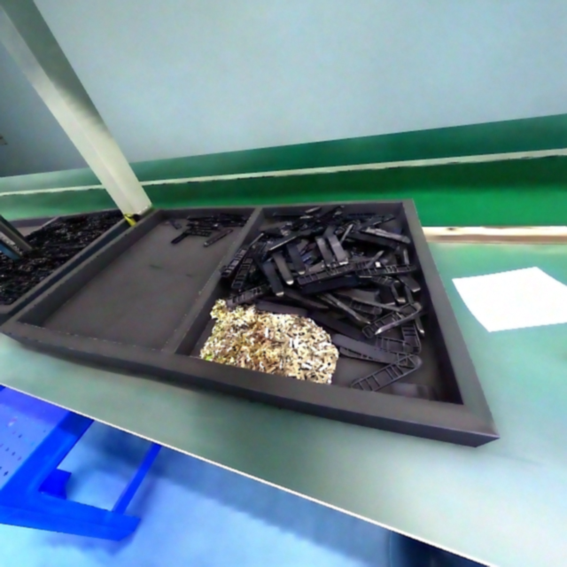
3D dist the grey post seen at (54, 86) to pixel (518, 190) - 0.713 metres
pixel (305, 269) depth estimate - 0.231 metres
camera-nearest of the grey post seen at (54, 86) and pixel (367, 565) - the grey post seen at (54, 86)
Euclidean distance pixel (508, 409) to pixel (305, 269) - 0.190 metres
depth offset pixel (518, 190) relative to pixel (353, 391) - 0.208 metres
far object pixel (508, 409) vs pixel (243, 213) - pixel (243, 213)
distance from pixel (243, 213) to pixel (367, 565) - 0.953 metres
